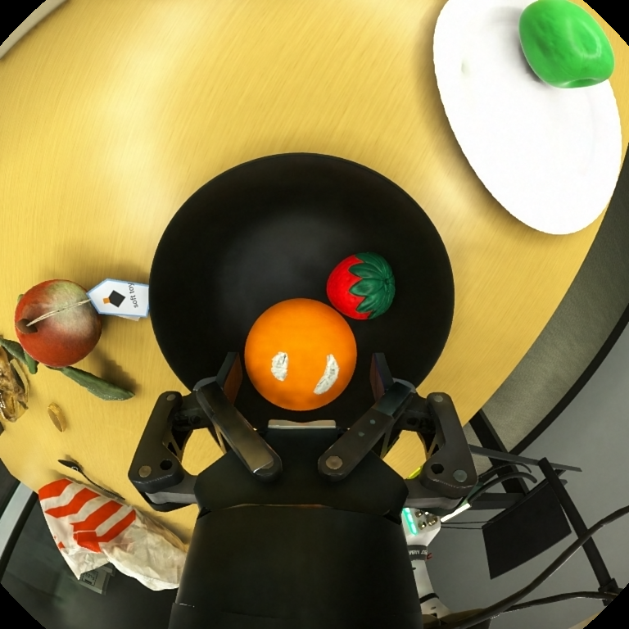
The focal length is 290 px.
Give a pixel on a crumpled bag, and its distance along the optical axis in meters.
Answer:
[112,531], 0.324 meters

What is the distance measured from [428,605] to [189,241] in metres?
0.62

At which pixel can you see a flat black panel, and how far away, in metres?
(540, 510), 0.622 metres

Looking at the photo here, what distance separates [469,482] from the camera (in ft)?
0.28

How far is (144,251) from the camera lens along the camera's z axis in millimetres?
190

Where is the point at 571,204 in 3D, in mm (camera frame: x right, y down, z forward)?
(224, -96, 163)

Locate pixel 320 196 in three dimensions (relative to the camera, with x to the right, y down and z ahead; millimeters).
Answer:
(4, -71, 163)

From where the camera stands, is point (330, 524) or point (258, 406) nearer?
point (330, 524)

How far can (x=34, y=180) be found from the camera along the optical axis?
0.487 feet

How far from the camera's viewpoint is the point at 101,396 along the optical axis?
0.23m

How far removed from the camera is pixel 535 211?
166 millimetres

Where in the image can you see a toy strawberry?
(373, 296)

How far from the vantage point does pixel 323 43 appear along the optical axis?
5.07 inches

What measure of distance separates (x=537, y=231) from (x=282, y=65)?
0.24m

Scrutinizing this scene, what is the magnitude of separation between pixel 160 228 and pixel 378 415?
0.19 m

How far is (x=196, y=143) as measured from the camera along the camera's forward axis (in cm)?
15.8

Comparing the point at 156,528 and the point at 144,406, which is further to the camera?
the point at 156,528

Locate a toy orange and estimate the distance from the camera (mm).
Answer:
(294,333), 158 mm

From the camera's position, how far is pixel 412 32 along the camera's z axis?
0.12 m

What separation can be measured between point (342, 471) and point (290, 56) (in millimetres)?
231
